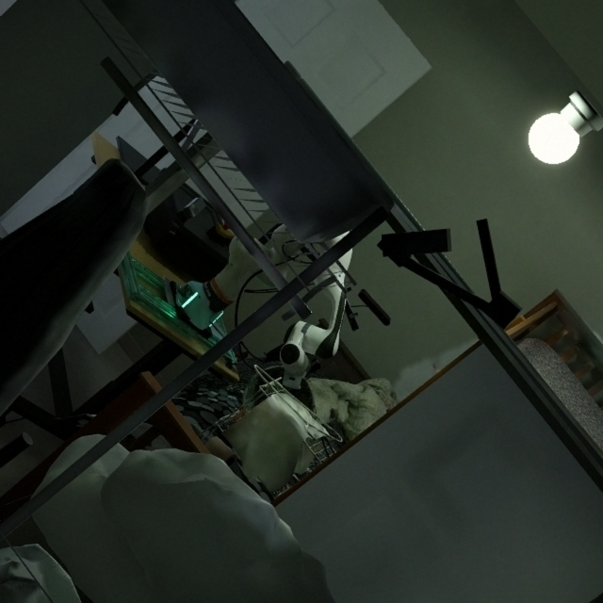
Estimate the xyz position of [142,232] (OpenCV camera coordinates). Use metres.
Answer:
(-0.635, -0.277, 5.438)

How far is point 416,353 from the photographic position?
20.342 feet

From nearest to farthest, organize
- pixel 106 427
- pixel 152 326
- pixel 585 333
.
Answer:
pixel 106 427 < pixel 152 326 < pixel 585 333

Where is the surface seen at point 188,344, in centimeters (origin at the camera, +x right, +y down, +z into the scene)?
(-41.9, 16.0, 506.0)

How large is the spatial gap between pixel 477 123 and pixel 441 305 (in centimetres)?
83.0

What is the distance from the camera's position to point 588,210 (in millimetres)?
5936

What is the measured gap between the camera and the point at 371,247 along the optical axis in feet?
20.426

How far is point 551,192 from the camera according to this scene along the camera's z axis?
597.6 centimetres

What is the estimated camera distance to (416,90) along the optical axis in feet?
20.062

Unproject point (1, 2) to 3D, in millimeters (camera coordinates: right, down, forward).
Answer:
(-1051, -1048, 4762)

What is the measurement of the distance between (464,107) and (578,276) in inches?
35.47

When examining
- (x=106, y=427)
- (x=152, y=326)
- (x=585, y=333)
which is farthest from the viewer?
(x=585, y=333)

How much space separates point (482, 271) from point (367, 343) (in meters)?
0.627

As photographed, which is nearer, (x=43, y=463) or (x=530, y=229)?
(x=43, y=463)

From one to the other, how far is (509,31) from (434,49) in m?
0.338

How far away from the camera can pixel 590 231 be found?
5940 mm

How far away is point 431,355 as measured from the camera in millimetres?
6182

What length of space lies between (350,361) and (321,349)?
144.6cm

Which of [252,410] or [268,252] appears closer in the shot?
[252,410]

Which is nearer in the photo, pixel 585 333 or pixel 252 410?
pixel 252 410

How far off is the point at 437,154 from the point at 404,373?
100.9 cm

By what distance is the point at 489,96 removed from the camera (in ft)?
19.763

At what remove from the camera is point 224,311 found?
6.453 m
